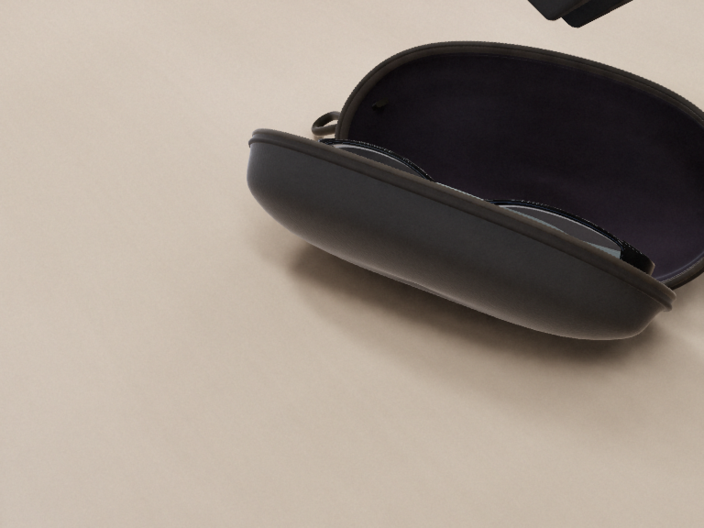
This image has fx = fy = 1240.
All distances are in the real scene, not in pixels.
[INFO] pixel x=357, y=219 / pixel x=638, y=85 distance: 4.5 inches
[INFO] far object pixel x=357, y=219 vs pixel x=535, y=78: pixel x=535, y=78
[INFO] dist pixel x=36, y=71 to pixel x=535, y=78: 11.7 inches
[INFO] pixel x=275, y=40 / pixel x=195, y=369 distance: 11.5 inches
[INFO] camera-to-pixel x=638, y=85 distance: 17.0 inches
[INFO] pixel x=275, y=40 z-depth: 26.0 inches
